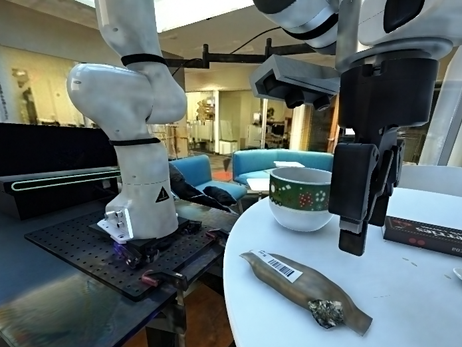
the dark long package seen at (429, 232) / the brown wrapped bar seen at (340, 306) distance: 10 in.
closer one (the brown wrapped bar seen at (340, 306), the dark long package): The brown wrapped bar.
